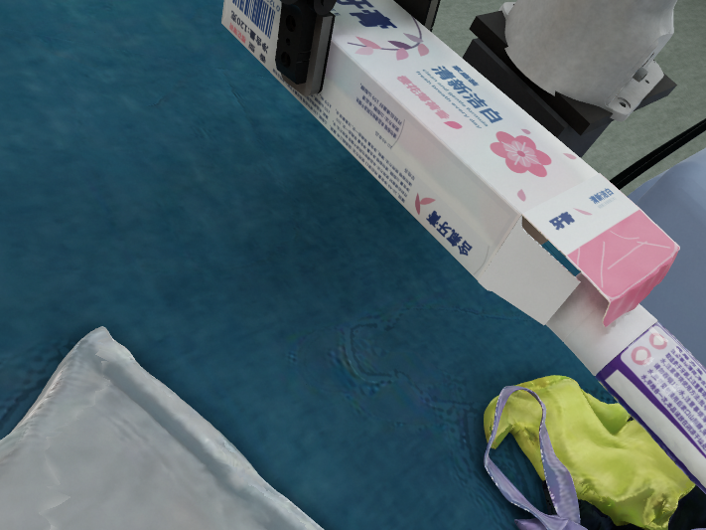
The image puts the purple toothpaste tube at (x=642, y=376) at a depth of 0.240m.
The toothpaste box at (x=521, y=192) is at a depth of 0.248m.
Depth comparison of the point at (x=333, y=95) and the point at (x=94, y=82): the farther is the point at (x=94, y=82).
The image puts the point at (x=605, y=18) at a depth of 0.625m.
